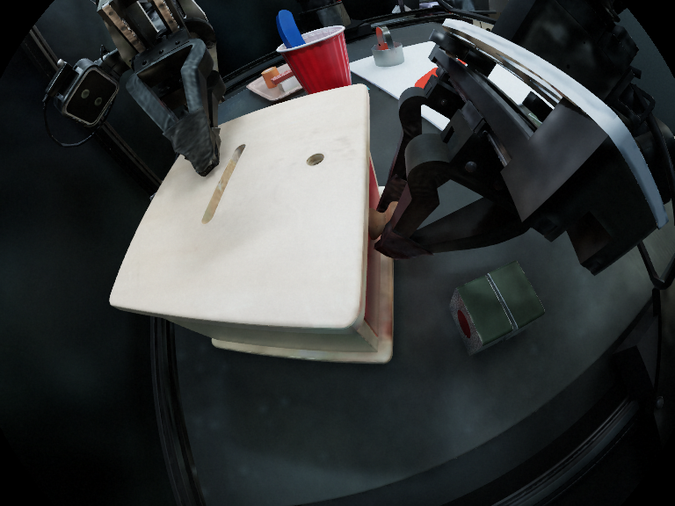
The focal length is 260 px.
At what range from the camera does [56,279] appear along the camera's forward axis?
0.404 ft

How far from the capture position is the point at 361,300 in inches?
2.94

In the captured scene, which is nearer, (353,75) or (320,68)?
(320,68)

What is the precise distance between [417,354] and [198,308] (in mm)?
134

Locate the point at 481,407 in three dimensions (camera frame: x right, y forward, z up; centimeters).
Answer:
(8.9, 12.6, -9.6)

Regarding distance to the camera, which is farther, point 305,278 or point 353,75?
point 353,75

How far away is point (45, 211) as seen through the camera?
0.123 m

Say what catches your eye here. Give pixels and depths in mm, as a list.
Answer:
- flat tray [272,95]: 444 mm
- red plastic cup [319,68]: 284 mm
- dark green block [481,320]: 122 mm
- silver metal container [389,58]: 358 mm
- wooden box [220,257]: 97 mm
- blue utensil handle [295,39]: 287 mm

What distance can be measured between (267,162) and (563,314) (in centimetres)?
21.5

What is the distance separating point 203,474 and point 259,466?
0.062 m

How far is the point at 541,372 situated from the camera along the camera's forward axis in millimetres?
122

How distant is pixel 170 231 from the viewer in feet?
0.391

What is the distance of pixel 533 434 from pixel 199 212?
9.32 inches

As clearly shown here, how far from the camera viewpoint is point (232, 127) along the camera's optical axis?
0.161m

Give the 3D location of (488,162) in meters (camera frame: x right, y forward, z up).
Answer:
(0.044, 0.065, 0.027)

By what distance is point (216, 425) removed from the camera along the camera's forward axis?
0.164 metres

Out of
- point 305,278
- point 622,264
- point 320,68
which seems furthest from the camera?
point 320,68

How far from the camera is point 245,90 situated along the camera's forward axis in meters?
0.531
